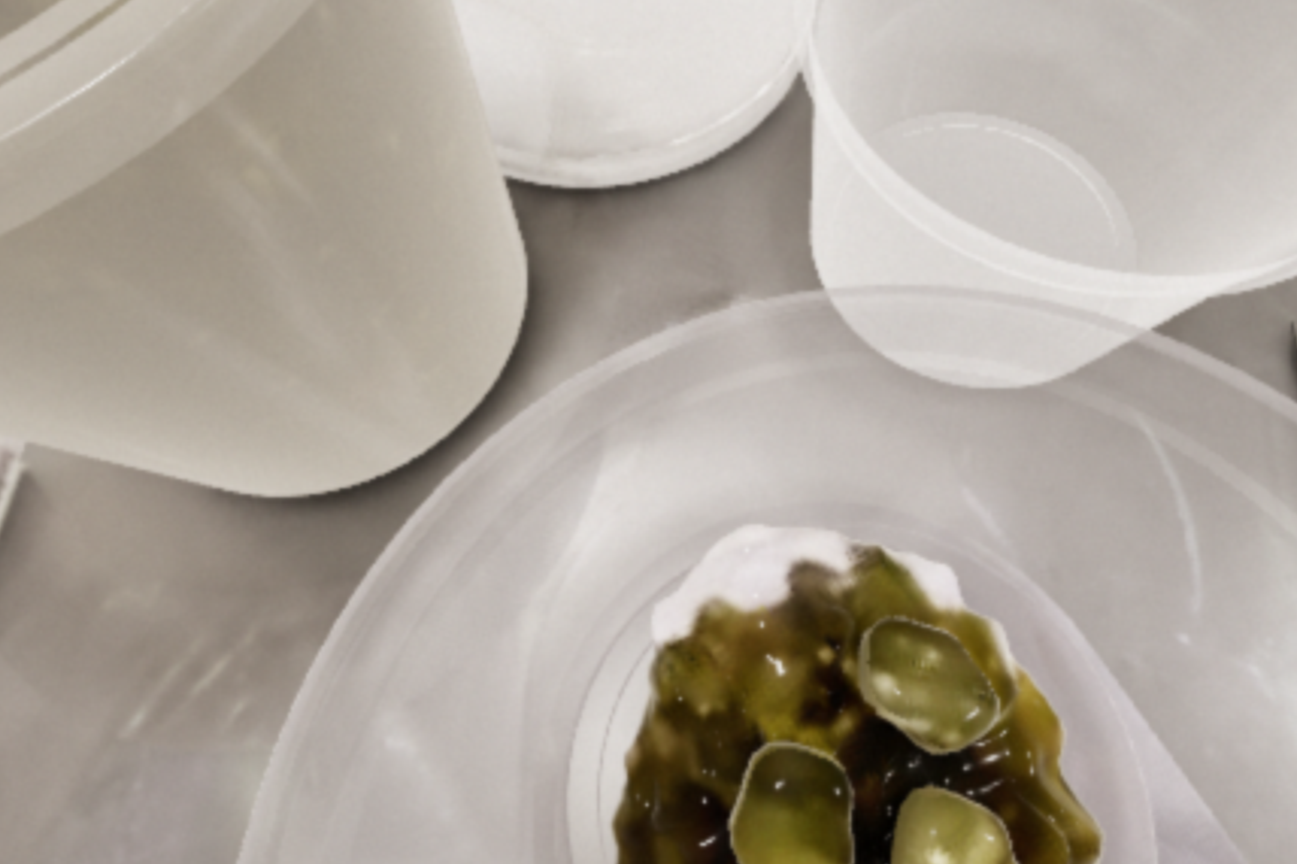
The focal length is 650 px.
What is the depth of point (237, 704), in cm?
20.6
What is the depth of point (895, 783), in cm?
13.4
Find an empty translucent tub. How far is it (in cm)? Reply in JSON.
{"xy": [1153, 50], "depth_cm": 22.3}
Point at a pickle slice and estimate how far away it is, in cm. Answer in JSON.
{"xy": [910, 665], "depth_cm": 13.1}
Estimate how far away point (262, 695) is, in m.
0.207
